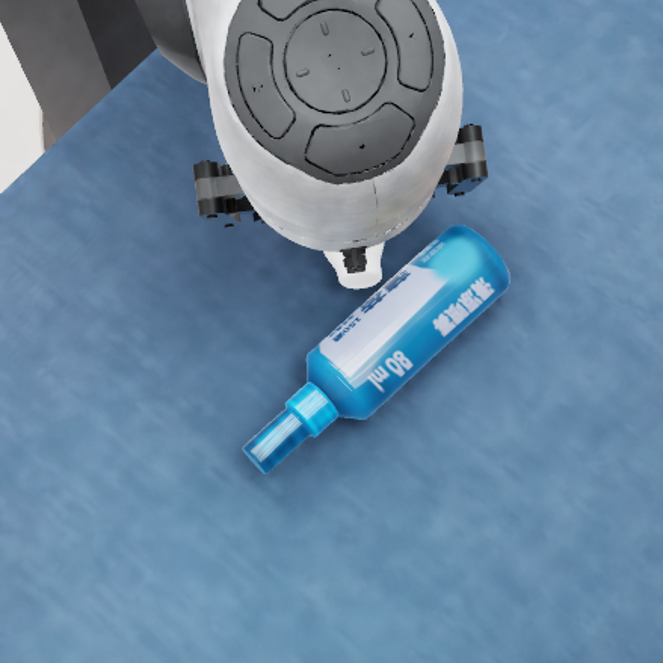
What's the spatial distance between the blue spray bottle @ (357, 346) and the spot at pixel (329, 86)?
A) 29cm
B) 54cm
A
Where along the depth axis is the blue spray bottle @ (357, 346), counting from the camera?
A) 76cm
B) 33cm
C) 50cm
A
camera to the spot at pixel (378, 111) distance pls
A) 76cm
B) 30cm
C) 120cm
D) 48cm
D
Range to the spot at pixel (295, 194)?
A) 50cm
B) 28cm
A
